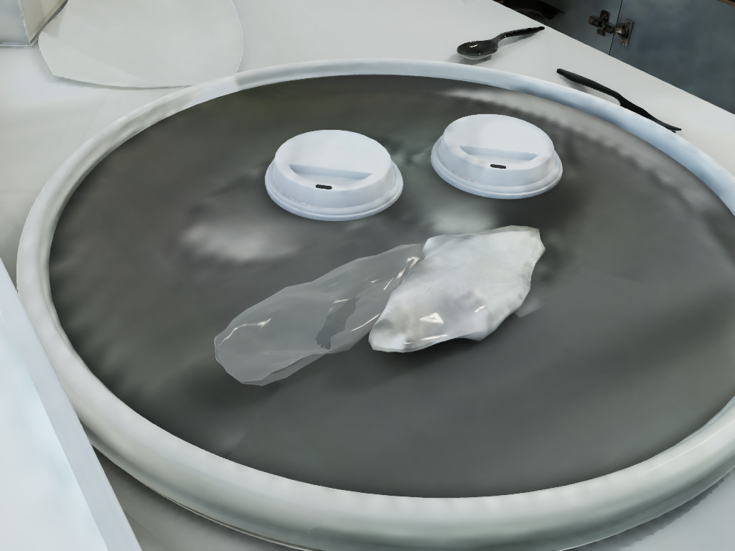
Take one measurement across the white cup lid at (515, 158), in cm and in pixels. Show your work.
True span ≈ 8.9 cm
Edge pixels: (432, 147), (561, 165)
Apparent span = √((561 − 432)² + (165 − 147)²) = 130 px
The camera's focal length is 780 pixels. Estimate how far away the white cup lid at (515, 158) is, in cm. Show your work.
Distance from the camera = focal length × true span / apparent span = 780 × 8.9 / 130 = 53.4 cm
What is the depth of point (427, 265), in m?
0.425
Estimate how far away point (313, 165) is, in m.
0.497
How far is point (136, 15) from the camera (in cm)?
79.0
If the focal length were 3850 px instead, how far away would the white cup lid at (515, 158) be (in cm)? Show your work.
Distance from the camera = focal length × true span / apparent span = 3850 × 8.9 / 130 = 263.6 cm
